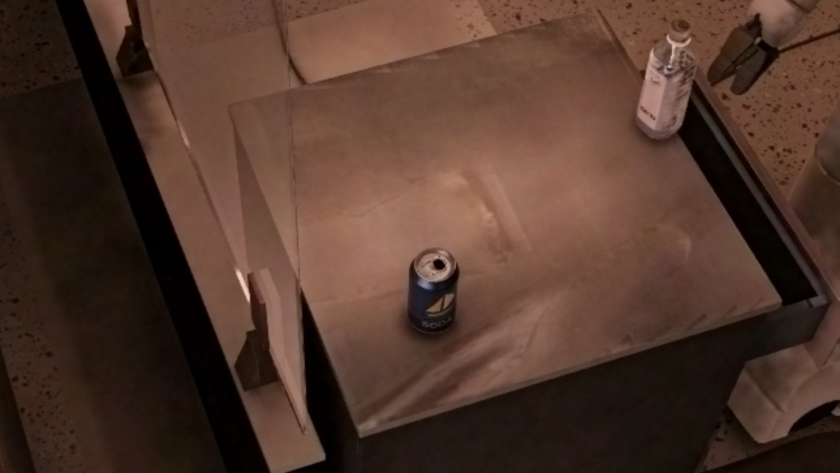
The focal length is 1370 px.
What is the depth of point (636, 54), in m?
3.321
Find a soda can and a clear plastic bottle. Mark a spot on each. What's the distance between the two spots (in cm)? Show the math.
Soda can: pixel (425, 274), depth ≈ 177.5 cm
Clear plastic bottle: pixel (673, 81), depth ≈ 193.0 cm
Offset in the image plane ≈ 45.9 cm
Depth offset = 193.0 − 177.5 = 15.5 cm
Total distance = √(offset in the image plane² + depth offset²) = √(45.9² + 15.5²) = 48.4 cm
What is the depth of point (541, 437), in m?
1.988
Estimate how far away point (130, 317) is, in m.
2.922
